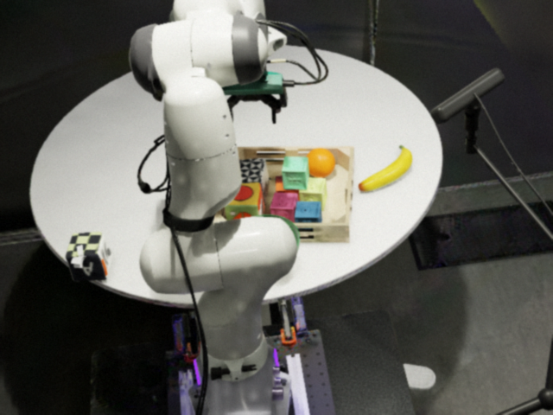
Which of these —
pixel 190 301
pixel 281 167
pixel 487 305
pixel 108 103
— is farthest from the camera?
pixel 487 305

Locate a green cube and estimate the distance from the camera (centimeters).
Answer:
(293, 169), 251.8 centimeters

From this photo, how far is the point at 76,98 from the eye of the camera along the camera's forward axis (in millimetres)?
3355

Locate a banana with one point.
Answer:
(404, 164)

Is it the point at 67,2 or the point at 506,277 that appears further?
the point at 506,277

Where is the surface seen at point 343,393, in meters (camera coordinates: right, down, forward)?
(0.125, 0.346, 2.095)

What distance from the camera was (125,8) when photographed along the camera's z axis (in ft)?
10.41

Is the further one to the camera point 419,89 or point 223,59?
point 419,89

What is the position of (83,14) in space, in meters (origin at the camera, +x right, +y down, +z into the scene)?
(-0.544, -0.544, 3.172)

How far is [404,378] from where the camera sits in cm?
211.1

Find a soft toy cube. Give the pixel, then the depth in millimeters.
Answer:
(91, 256), 2397 millimeters

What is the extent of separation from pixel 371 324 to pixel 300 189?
0.44m

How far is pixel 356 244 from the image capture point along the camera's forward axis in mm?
2475

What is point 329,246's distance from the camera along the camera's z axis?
8.123 ft

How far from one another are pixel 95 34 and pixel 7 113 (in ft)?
1.27

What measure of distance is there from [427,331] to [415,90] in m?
0.73

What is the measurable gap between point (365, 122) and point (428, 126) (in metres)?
0.15

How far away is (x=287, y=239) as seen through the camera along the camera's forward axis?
5.921ft

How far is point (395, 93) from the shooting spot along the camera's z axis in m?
2.89

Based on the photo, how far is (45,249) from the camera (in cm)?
363.6
